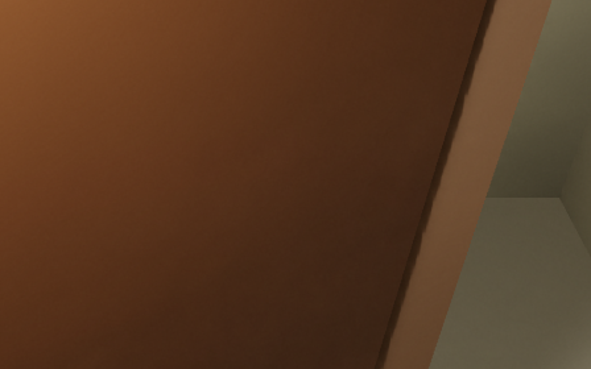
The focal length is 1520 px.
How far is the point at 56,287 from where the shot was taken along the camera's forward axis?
1.68 m

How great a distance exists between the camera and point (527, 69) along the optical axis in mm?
2182

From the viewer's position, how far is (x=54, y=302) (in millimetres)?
1698

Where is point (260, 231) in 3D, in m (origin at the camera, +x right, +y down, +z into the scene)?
(-0.044, 0.060, 1.950)

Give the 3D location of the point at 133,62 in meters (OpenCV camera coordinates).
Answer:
(-0.163, -0.123, 1.559)

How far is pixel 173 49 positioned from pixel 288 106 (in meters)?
0.26

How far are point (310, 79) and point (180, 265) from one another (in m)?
0.27

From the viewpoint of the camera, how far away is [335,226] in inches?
82.62

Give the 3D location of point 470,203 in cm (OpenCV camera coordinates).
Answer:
(26.8, 2.9, 233.3)

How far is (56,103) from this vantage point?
1.50 metres

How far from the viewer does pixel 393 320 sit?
2.47m

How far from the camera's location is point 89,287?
1732mm

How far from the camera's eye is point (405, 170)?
216.4cm

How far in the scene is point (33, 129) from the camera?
4.929 ft
